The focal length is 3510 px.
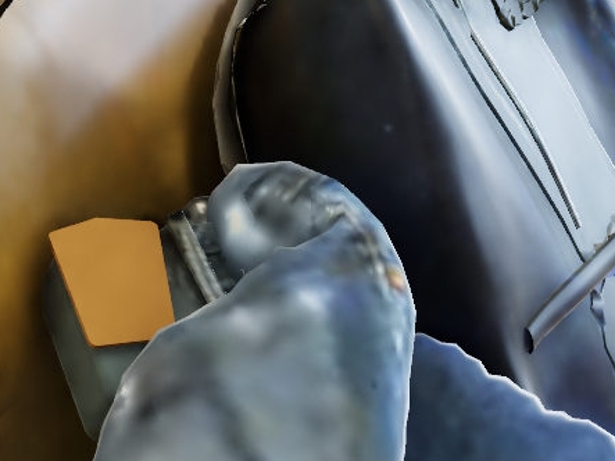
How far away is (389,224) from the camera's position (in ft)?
5.204

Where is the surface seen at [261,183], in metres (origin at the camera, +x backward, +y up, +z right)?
(-1.558, 0.021, -0.020)

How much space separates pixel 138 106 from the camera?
5.271 ft

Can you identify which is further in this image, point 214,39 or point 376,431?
point 214,39

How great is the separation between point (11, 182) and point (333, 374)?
16.8 centimetres

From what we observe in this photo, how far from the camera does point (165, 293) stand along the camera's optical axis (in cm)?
153.6

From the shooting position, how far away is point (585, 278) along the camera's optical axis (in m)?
1.688

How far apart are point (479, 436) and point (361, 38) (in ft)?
0.612

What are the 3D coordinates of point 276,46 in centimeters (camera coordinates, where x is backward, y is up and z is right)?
(-159.7, 8.4, -1.4)

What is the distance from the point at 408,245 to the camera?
1.587 m

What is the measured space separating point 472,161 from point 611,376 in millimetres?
154

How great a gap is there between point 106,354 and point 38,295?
0.178ft

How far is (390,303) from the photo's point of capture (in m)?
1.510

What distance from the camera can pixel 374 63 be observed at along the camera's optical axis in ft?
5.176

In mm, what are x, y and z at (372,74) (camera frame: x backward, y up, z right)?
(-1577, 70, 29)

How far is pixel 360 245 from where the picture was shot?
1.521 metres

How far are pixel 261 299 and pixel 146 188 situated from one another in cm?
13.7

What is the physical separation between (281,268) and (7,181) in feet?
0.416

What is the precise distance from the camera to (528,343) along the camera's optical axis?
64.22 inches
